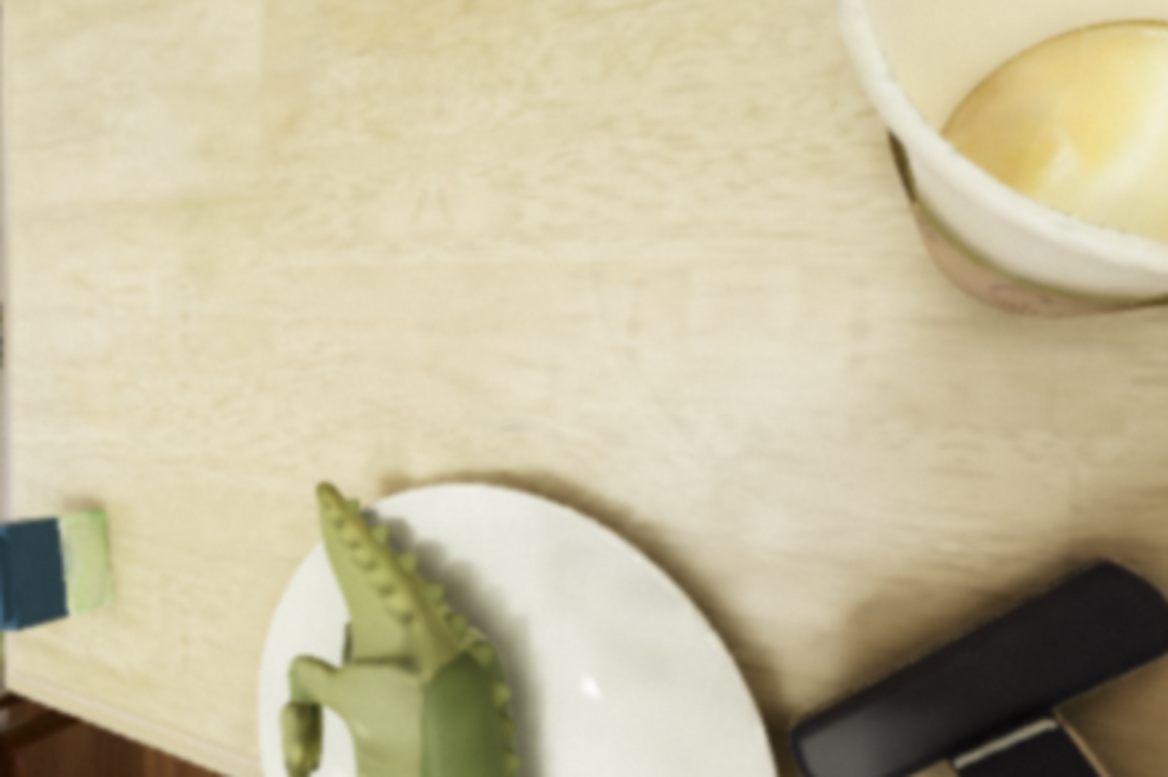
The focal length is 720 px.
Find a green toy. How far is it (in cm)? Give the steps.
Pixel: (427, 700)
Edges: (287, 773), (514, 743)
Apparent size = √((514 − 287)² + (773 − 743)²) = 229 px
Actual size ≈ 6.5 cm
Distance = focal length × actual size / apparent size = 720 × 6.5 / 229 = 20.4 cm
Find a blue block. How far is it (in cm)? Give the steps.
Pixel: (53, 551)
Edges: (27, 518), (42, 623)
Apparent size = √((42 − 27)² + (623 − 518)²) = 106 px
Actual size ≈ 4.3 cm
Distance = focal length × actual size / apparent size = 720 × 4.3 / 106 = 29.2 cm
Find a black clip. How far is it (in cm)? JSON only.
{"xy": [1002, 689], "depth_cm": 16.2}
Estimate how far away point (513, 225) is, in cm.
22.1
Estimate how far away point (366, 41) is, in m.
0.241
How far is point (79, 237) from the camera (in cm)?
31.0
